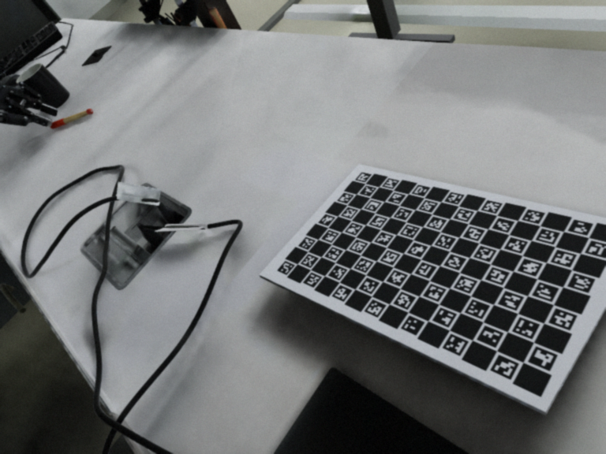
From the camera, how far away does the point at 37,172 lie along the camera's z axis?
100.3cm

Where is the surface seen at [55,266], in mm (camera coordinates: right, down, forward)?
(-416, 67, 742)

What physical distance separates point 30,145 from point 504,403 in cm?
119.7

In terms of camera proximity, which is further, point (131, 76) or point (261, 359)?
point (131, 76)

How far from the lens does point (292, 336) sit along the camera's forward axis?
477 millimetres

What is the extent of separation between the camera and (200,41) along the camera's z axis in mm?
1083

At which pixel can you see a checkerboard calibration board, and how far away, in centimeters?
(458,311), 39.3 centimeters

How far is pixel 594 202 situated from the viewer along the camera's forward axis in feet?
1.415

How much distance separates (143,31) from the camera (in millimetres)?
1310

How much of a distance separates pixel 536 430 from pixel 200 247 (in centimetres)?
45.0

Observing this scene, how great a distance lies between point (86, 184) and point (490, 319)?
786 mm

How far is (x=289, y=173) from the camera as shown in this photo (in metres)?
0.645

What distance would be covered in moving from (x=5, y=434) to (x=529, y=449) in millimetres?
1850

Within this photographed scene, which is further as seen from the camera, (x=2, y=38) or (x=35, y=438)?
(x=2, y=38)

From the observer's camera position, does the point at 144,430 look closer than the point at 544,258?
No

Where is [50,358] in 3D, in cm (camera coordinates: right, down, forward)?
(-99.1, 51.5, 172.9)

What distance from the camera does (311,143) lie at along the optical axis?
0.667 metres

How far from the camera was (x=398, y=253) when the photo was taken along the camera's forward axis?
461mm
